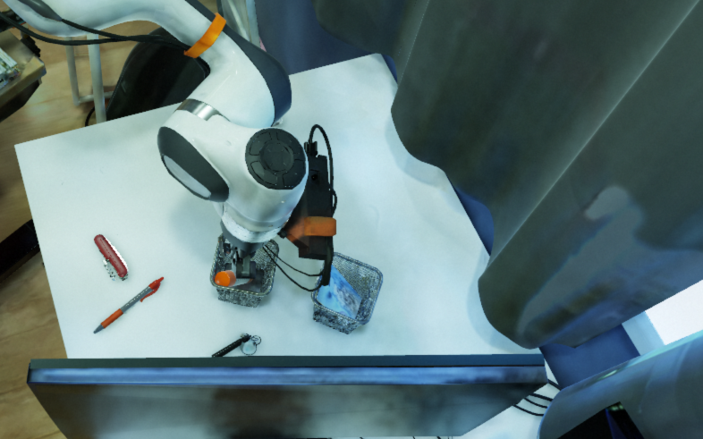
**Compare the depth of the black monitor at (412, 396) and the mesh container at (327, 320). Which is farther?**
the mesh container

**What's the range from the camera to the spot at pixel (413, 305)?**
1.33 metres

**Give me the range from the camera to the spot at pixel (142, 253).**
1.28 metres

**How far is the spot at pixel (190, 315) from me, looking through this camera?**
1.25 metres

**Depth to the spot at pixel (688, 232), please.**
0.82 metres

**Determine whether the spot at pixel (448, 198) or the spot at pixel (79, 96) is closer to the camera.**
the spot at pixel (448, 198)

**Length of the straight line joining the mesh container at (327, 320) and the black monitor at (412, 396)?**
0.42 metres

